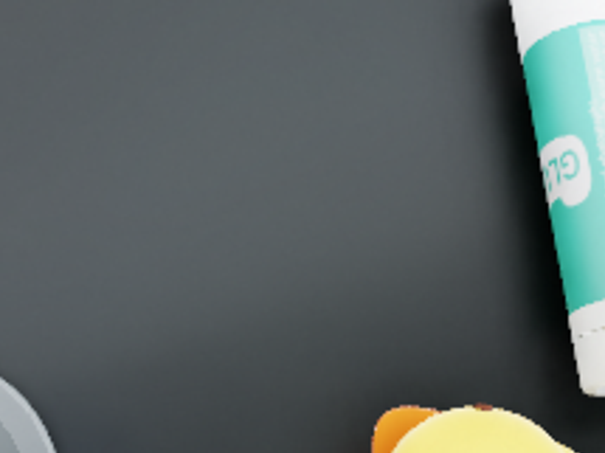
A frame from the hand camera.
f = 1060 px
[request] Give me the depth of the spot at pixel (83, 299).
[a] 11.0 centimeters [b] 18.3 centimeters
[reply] b
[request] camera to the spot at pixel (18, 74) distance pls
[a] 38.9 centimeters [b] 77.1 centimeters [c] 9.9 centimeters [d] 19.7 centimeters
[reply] d
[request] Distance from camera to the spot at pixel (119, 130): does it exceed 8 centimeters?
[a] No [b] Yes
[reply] b
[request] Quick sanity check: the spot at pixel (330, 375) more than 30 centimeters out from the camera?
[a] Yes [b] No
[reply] b
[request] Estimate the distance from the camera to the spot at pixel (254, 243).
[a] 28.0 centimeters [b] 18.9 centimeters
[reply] b
